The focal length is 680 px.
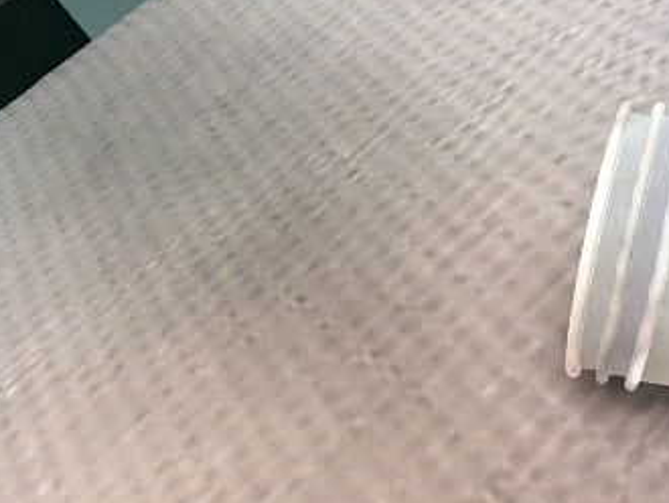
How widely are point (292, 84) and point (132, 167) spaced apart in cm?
8.3

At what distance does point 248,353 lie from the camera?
240mm

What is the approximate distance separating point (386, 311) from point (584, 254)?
0.098 m

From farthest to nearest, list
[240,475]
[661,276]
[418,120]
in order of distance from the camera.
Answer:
[418,120]
[240,475]
[661,276]

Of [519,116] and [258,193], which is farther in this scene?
[258,193]

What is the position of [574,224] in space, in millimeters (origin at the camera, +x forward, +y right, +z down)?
(219, 80, -9)

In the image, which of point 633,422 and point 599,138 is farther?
point 599,138

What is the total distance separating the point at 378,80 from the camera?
0.965ft

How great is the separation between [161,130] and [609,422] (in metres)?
0.241

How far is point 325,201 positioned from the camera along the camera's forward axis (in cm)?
26.6

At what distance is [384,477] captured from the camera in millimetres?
197

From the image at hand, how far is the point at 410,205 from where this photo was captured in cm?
24.9

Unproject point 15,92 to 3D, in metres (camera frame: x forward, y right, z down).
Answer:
(0.512, -0.227, -0.114)

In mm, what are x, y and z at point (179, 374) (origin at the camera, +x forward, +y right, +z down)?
(247, -54, 43)

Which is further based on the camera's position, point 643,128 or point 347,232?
point 347,232

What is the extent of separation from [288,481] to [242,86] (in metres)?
0.192

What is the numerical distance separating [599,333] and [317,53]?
0.216 meters

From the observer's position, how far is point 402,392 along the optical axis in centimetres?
21.0

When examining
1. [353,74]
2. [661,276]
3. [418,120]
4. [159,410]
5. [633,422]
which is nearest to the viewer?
[661,276]

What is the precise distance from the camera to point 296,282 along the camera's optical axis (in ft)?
0.818

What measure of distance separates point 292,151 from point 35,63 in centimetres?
30.6

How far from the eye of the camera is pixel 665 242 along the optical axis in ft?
0.429

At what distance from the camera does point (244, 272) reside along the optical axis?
262 millimetres
